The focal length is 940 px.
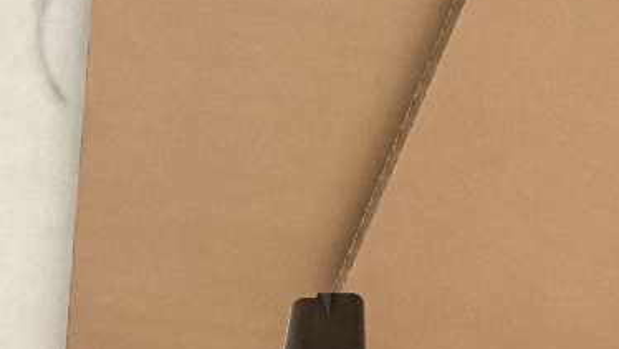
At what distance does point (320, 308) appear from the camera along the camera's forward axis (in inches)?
4.95

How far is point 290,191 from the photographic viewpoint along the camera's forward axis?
224 mm

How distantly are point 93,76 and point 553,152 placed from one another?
10.7 centimetres

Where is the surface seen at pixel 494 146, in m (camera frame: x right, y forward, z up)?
(0.042, 0.211, 0.006)

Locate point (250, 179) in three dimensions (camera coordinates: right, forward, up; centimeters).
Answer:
(-1.4, 22.3, -0.1)

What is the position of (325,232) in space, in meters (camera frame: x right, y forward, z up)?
(0.004, 0.226, -0.014)

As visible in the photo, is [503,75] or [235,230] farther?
[235,230]

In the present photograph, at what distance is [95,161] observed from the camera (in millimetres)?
223

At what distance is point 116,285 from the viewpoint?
0.758 ft

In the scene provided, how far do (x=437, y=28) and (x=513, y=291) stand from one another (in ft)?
0.211

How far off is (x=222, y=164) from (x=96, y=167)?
0.030m

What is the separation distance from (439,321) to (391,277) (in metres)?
0.016

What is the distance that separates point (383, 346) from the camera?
0.224m

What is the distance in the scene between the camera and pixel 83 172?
224mm

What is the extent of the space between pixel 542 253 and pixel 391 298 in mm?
37

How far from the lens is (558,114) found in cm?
20.8

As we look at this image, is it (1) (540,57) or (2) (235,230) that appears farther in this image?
(2) (235,230)

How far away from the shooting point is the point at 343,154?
221 mm

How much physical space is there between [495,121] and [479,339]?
0.053 m

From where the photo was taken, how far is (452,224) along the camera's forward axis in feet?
0.707
